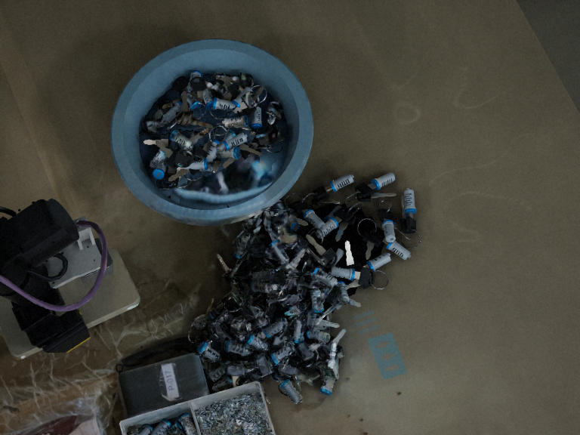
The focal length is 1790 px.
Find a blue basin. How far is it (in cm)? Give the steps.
Pixel: (279, 86)
Opposite edges: (110, 132), (313, 132)
Span in the image = 313 - 110 = 203 px
True span ~ 26.0 cm
Distance from the camera = focal length * true span / span in the image = 1790 * 26.0 / 203 = 229.3 cm
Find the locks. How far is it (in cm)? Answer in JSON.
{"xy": [254, 112], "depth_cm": 230.2}
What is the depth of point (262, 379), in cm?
220.6
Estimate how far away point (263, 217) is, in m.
2.322
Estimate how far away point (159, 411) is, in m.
2.185
